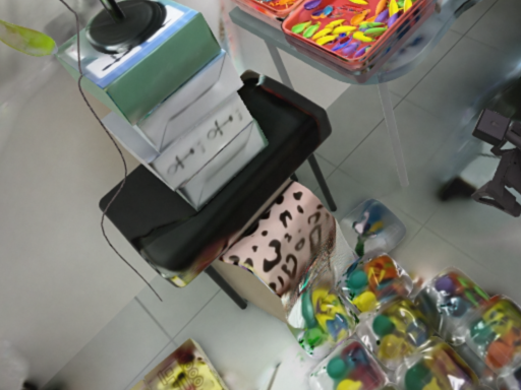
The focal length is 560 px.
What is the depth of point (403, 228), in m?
1.368
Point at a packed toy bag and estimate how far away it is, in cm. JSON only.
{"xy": [514, 334], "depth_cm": 115.0}
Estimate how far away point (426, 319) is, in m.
1.222
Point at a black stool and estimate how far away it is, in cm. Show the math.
Location: (295, 124)
Endpoints: (157, 273), (314, 102)
Span in the image = √((314 − 157)² + (273 − 102)²) = 232 px
Physical span ≈ 44.0 cm
Depth = focal length × physical span ÷ span in the image = 560 × 44.0 ÷ 232 = 106.2 cm
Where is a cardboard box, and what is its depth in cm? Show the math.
Location: (143, 79)
Endpoints: (89, 92), (188, 7)
Span in the image = √((188 − 89)² + (92 − 7)²) = 130 px
Physical span ≈ 21.0 cm
Depth = focal length × physical span ÷ span in the image = 560 × 21.0 ÷ 130 = 90.5 cm
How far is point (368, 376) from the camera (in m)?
1.163
